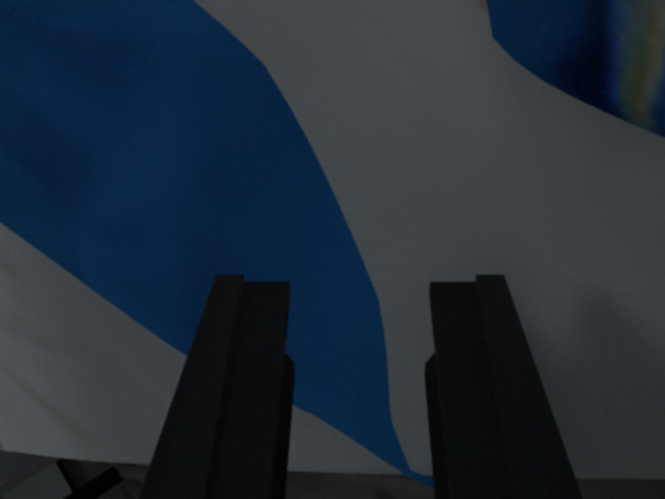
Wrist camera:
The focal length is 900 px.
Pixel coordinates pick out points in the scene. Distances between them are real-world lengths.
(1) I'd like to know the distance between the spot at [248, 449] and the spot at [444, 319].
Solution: 3.8 cm
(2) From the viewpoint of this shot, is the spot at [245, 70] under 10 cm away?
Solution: No
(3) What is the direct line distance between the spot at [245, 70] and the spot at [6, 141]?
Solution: 14.1 cm
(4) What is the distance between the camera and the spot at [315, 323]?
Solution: 24.1 cm
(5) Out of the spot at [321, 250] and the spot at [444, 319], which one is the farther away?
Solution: The spot at [321, 250]
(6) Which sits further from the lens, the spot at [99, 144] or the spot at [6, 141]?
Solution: The spot at [6, 141]
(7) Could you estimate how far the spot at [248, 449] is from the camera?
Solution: 11.9 cm
